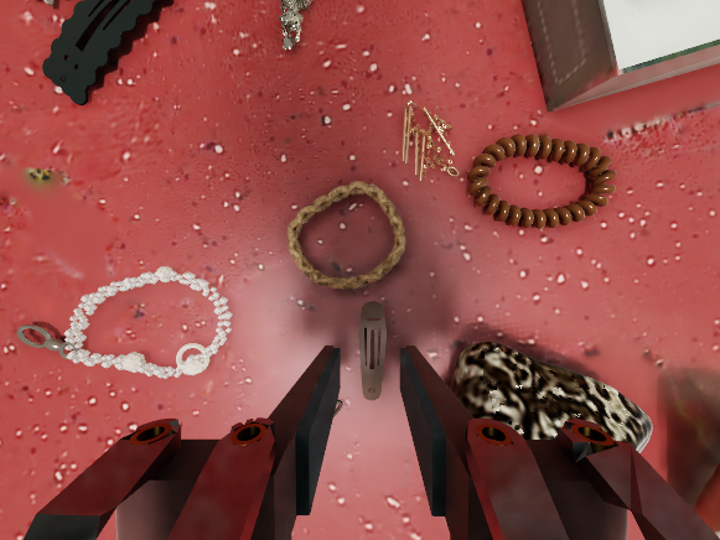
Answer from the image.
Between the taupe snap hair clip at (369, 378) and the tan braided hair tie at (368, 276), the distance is 0.054m.
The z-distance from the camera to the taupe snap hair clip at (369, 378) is 0.128m.
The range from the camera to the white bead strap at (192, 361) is 0.130m.
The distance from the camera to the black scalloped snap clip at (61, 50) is 0.132m.
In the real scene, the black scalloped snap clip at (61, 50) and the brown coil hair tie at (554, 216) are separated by 0.256m, point to point.
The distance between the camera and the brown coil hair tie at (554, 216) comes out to 0.116m.
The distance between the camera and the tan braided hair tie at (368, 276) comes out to 0.123m.
